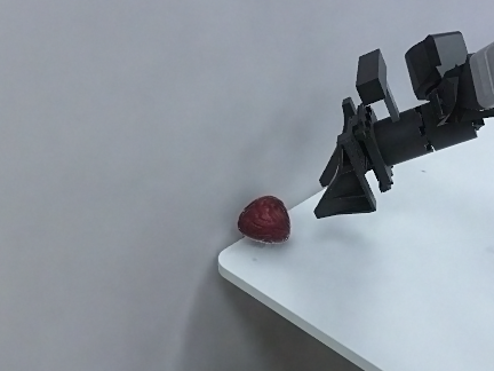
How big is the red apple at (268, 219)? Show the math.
Physical span ≈ 7.0 cm
Endpoints: (237, 219), (290, 219)
Apparent span = 290 − 237 = 53 px
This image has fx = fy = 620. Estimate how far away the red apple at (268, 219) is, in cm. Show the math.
Distance = focal length × physical span / apparent span = 620 × 7.0 / 53 = 81.9 cm
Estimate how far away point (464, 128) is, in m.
0.68
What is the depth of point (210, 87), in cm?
72.5
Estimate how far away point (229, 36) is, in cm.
70.9
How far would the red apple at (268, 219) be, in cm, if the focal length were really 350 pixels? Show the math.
Distance = focal length × physical span / apparent span = 350 × 7.0 / 53 = 46.2 cm
